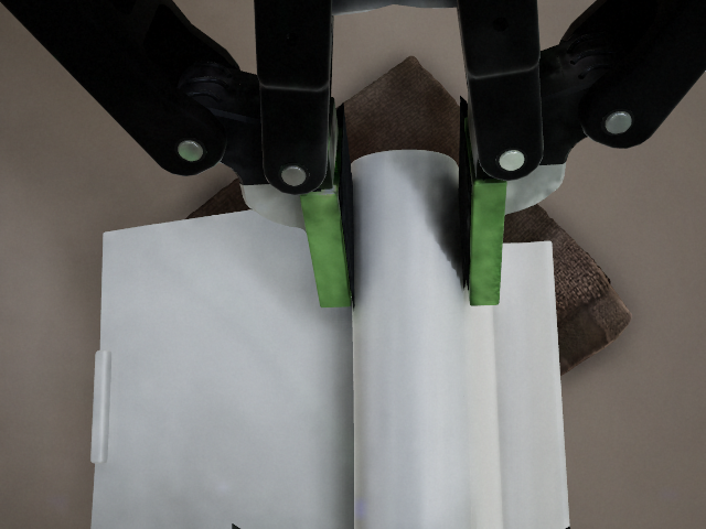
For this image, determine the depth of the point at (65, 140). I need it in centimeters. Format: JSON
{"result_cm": 32.5}
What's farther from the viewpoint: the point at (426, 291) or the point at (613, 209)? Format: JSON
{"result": "point at (613, 209)"}
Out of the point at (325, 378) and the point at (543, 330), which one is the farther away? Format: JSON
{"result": "point at (543, 330)"}
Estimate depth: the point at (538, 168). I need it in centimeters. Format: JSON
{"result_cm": 15.6}
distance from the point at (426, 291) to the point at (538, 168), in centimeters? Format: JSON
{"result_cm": 3.5}
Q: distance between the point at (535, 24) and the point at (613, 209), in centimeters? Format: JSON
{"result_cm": 30.4}
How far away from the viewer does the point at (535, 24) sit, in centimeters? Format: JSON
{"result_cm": 12.5}
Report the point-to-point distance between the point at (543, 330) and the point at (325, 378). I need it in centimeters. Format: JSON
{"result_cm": 10.1}
